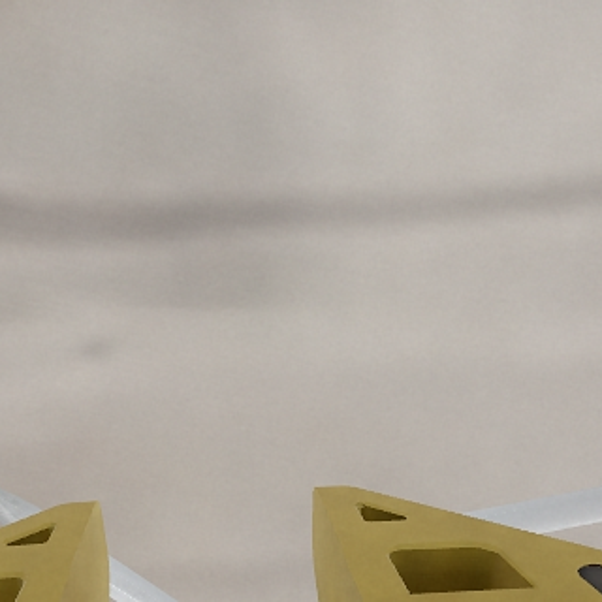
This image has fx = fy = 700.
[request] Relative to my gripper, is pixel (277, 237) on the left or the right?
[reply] From what I can see, right.
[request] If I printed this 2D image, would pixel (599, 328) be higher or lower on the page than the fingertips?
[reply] Pixel (599, 328) is higher in the 2D image.
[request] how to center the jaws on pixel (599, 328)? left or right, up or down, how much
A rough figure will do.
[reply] Slide 8cm right and 0cm up.
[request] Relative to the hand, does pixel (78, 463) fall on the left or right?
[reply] Pixel (78, 463)? left.
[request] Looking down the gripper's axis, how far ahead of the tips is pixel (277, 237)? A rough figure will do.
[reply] Approximately 4cm.
